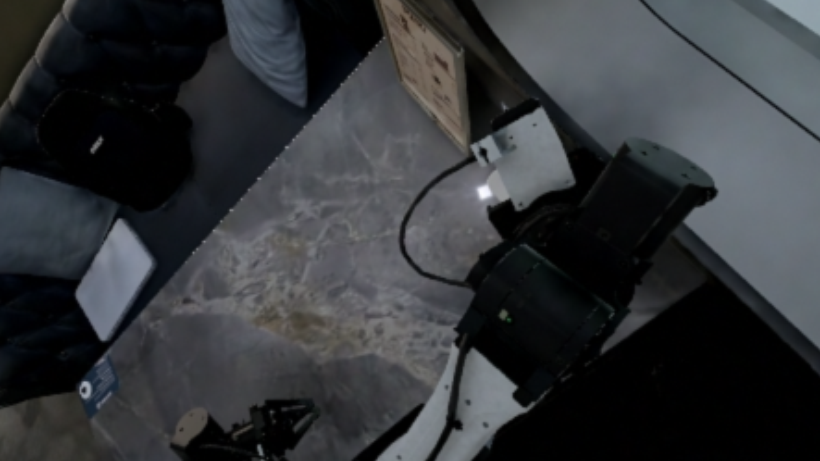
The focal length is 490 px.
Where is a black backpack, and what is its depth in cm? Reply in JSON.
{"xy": [108, 156], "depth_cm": 156.3}
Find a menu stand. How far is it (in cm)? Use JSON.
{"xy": [421, 43], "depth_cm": 71.9}
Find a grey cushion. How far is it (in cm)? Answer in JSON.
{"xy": [73, 221], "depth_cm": 172.1}
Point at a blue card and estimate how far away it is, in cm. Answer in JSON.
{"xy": [106, 373], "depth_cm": 133.1}
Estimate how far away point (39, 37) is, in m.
1.497
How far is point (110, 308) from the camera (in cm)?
178.3
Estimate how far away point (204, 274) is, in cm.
118.2
